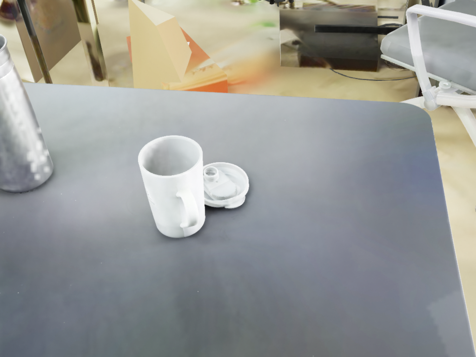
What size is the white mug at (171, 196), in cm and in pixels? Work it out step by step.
Actual size ≈ 14.4 cm
Edge pixels: (169, 135), (173, 237)
Size in pixels = √((173 − 169)² + (237 − 135)²) = 102 px
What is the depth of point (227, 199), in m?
0.84
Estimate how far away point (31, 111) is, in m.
0.83
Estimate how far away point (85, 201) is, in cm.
85.5
